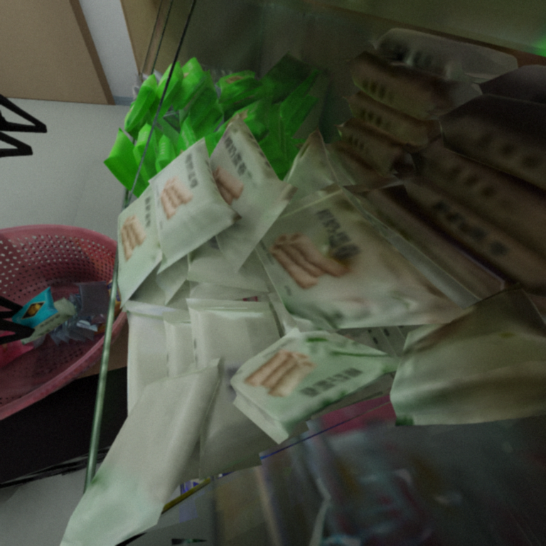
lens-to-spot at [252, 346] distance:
126 mm
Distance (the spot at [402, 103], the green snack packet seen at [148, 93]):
241 mm
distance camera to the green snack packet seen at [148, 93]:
216 mm
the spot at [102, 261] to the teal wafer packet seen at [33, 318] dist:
224 mm
